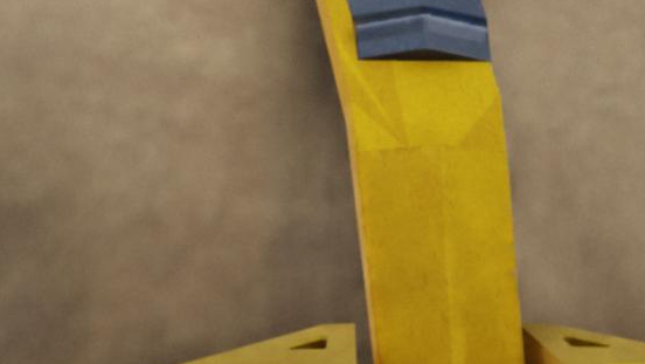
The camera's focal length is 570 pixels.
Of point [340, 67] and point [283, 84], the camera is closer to point [340, 67].
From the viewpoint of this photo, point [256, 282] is 11.4 cm away.
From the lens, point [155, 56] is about 13.5 cm away.
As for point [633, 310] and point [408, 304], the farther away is point [633, 310].
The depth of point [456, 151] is 8.1 cm.
